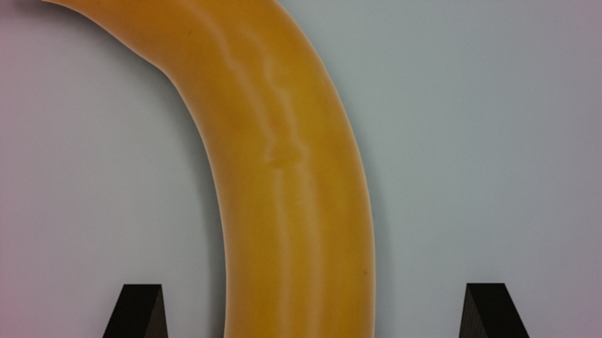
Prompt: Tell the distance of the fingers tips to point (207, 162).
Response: 0.070 m

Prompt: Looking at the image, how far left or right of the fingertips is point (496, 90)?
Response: right: 0.064 m

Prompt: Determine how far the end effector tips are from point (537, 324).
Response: 0.101 m

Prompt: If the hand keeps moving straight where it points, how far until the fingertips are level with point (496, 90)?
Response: 0.100 m

